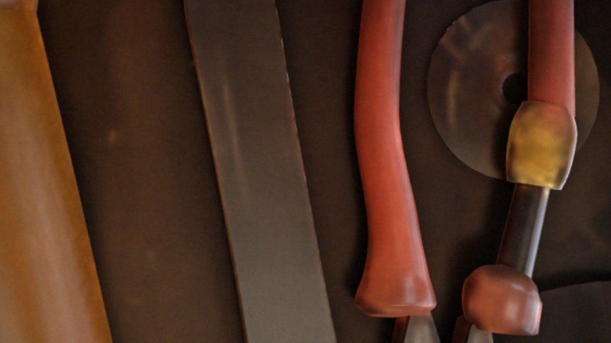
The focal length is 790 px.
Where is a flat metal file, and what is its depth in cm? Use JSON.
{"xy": [299, 308], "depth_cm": 21.7}
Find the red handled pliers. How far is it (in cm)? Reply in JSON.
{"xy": [514, 291], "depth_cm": 21.0}
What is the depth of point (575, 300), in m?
0.23
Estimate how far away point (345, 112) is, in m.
0.23
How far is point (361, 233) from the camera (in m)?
0.23
